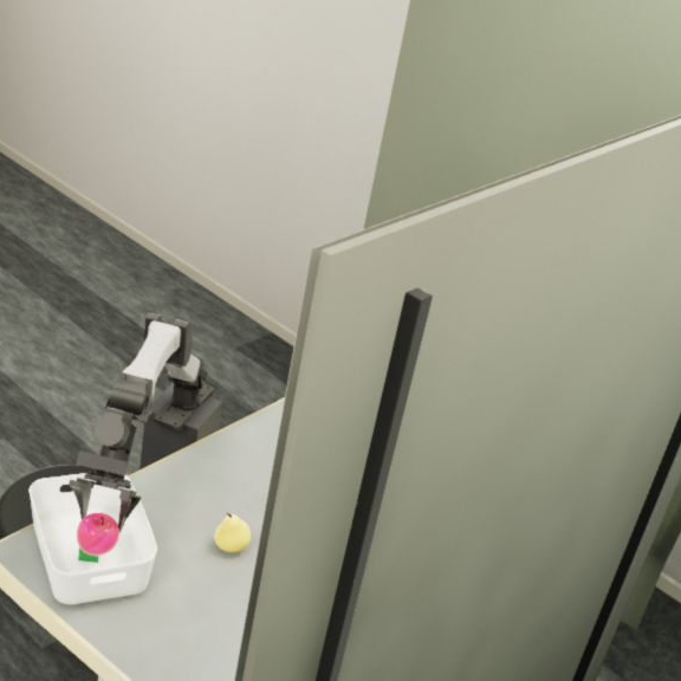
Input: Could you tell me the width of the yellow pear seen at (233, 536)?
Output: 0.2ft
Input: Could you tell me the width of the red apple seen at (91, 536)?
Output: 0.3ft
